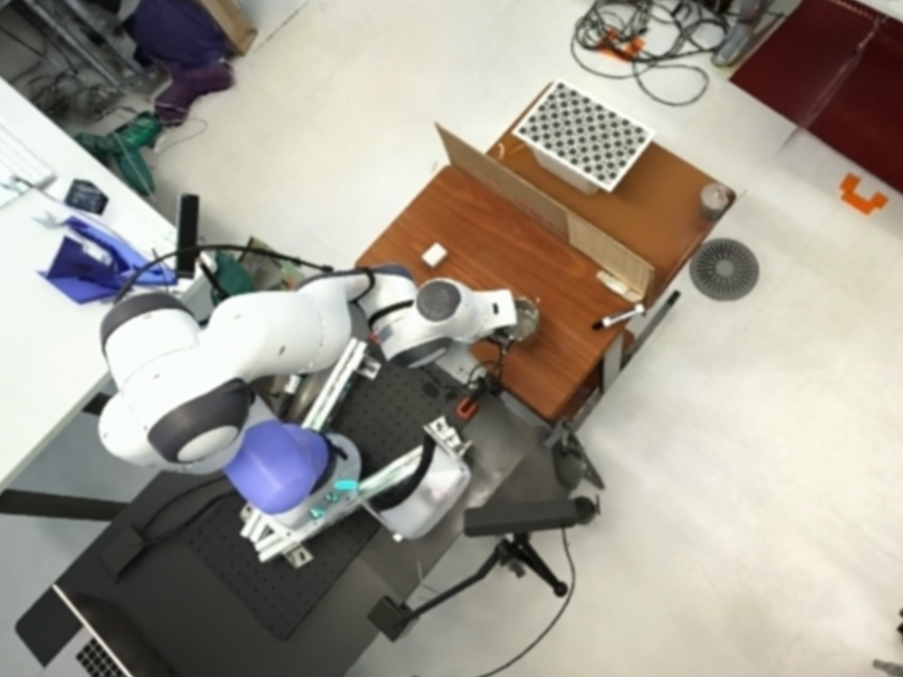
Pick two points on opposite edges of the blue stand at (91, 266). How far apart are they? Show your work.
Real size ≈ 17.0 cm
Edge pixels: (72, 301), (110, 235)
Size in pixels = sqrt((110 - 72)^2 + (301 - 235)^2) = 76 px
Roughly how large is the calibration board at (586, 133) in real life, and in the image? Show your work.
Real size ≈ 30.3 cm
Edge pixels: (535, 103), (634, 163)
Size in pixels = sqrt((634 - 535)^2 + (163 - 103)^2) = 116 px
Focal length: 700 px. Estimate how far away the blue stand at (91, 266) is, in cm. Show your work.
Distance = focal length * real size / size in pixels = 700 * 17.0 / 76 = 156.6 cm
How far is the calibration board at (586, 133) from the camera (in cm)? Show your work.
Distance = focal length * real size / size in pixels = 700 * 30.3 / 116 = 182.8 cm
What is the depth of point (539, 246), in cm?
163.1
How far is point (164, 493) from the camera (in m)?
1.519
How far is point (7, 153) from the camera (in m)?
1.752
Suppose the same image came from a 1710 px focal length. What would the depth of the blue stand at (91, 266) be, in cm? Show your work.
Distance = focal length * real size / size in pixels = 1710 * 17.0 / 76 = 382.5 cm
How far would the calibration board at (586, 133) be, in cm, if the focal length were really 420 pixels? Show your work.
Distance = focal length * real size / size in pixels = 420 * 30.3 / 116 = 109.7 cm
